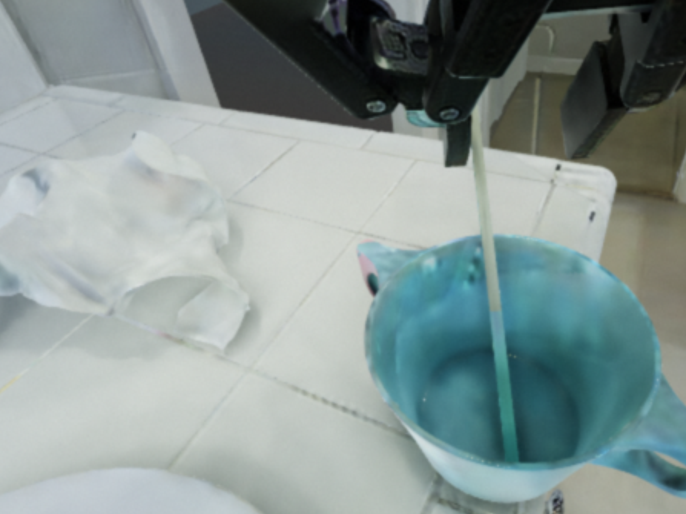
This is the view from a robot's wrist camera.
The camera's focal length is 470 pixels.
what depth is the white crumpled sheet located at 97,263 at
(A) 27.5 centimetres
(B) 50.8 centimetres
A
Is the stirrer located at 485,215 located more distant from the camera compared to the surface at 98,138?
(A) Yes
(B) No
B
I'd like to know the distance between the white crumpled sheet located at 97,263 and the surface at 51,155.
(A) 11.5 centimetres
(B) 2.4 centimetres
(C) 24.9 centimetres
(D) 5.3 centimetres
C
